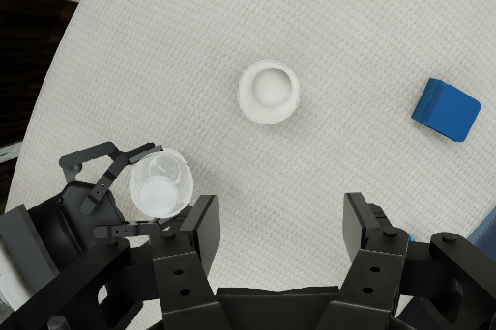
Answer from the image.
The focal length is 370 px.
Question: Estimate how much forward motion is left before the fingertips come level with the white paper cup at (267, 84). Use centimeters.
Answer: Along the gripper's pointing direction, the white paper cup at (267, 84) lies ahead of the fingertips by 34.1 cm.

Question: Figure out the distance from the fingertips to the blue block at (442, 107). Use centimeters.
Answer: Measured at the fingertips, my distance to the blue block at (442, 107) is 34.3 cm.

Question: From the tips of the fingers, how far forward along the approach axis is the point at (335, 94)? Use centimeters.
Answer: The forward distance from the fingertips along the gripper's pointing direction to the point at (335, 94) is 34.5 cm.

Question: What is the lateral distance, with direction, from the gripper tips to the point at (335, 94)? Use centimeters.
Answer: The lateral shift required before the jaws line up with the point at (335, 94) is 6.9 cm to the right.

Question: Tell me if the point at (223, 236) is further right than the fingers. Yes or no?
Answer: no

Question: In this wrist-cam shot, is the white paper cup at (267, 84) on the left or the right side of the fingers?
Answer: The white paper cup at (267, 84) lies to the gripper's left.

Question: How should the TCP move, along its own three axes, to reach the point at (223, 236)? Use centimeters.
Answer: The hand-frame displacement from the fingertips to the point at (223, 236) is 9.4 cm to the left, 19.1 cm down and 34.9 cm forward.

